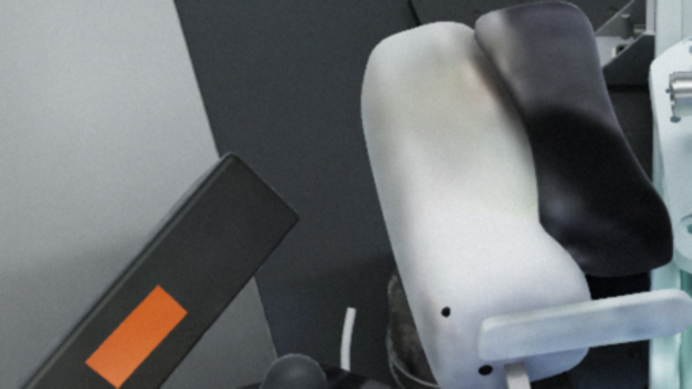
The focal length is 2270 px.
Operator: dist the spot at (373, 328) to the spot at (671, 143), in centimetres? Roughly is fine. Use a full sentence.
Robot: Going straight from the spot at (373, 328) to the spot at (671, 143) covers 18 cm.
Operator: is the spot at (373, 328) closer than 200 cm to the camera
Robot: Yes.
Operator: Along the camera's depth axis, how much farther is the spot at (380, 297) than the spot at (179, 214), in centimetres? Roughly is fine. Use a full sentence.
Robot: The extra depth of the spot at (380, 297) over the spot at (179, 214) is 50 cm.
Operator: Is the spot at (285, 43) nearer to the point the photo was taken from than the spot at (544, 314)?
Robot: No.
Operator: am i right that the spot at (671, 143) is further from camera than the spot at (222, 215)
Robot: Yes.
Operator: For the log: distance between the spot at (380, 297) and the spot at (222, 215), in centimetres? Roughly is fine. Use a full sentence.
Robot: The spot at (222, 215) lies at a distance from the spot at (380, 297) of about 50 cm.
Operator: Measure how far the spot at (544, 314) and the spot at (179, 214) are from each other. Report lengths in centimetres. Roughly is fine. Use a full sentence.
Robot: A straight line from the spot at (544, 314) to the spot at (179, 214) would be 32 cm long.
